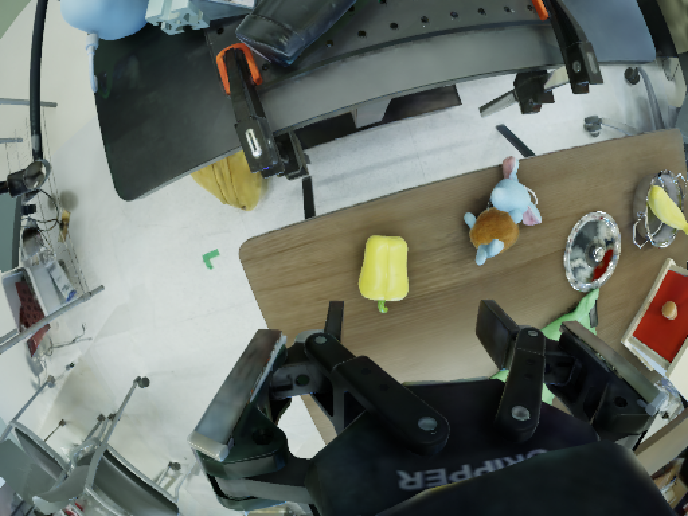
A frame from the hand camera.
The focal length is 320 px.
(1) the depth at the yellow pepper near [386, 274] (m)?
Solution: 0.270 m
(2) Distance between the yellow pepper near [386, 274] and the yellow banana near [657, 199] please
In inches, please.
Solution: 13.6 in
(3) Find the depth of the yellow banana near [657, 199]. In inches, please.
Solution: 9.3 in
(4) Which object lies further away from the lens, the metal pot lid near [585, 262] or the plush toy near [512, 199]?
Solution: The metal pot lid
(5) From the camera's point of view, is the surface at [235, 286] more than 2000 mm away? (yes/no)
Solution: No
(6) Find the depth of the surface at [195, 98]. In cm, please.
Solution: 22.0 cm
